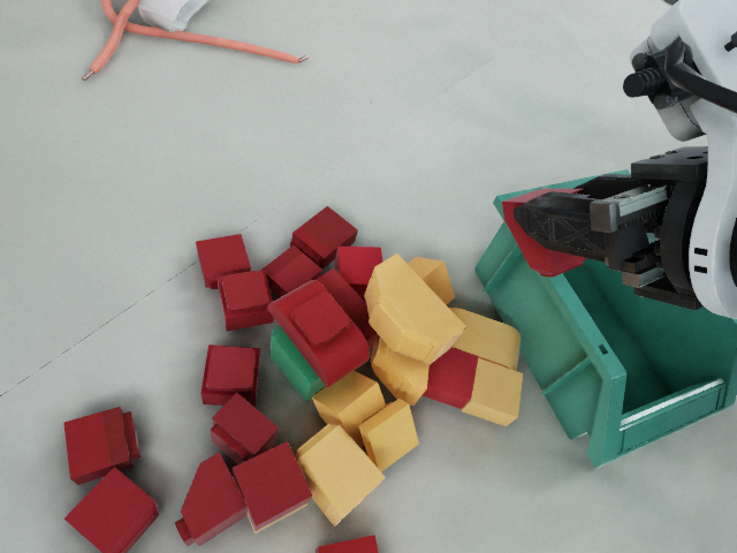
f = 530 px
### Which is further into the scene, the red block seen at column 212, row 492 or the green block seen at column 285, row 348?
The green block

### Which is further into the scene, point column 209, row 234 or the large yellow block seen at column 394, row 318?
Point column 209, row 234

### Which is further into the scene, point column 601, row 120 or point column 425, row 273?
Point column 601, row 120

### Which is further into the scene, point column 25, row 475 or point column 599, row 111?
Point column 599, row 111

